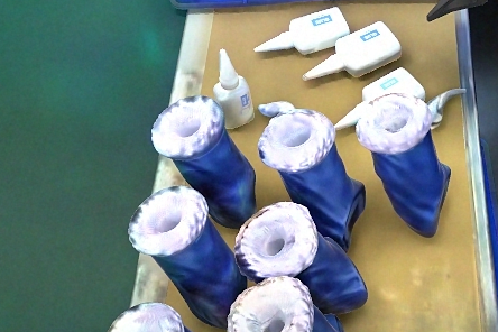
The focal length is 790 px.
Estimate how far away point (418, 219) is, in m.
0.913
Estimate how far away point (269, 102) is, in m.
1.097
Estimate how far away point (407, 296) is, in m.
0.910
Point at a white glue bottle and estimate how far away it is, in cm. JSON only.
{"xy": [369, 54], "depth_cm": 108.8}
